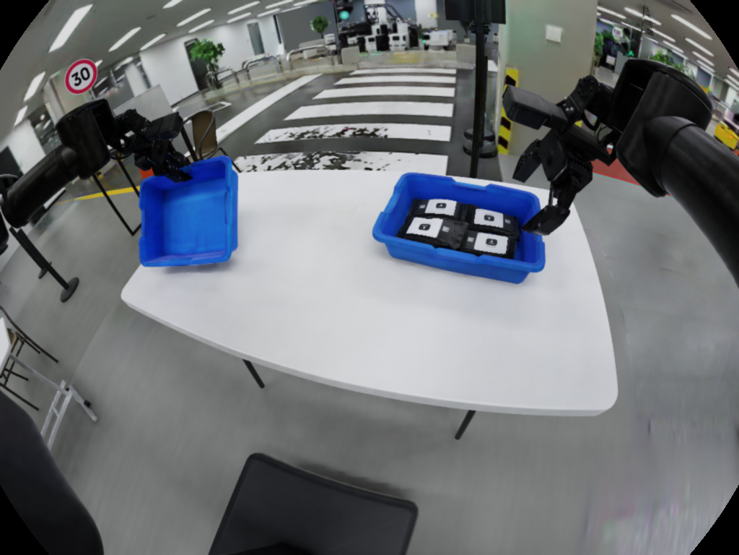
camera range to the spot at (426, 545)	724 mm.
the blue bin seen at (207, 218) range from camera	645 mm.
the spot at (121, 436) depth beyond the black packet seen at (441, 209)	417 mm.
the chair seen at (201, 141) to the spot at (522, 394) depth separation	1515 mm.
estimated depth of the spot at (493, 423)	997 mm.
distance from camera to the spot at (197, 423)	1098 mm.
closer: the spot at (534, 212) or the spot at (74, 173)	The spot at (74, 173).
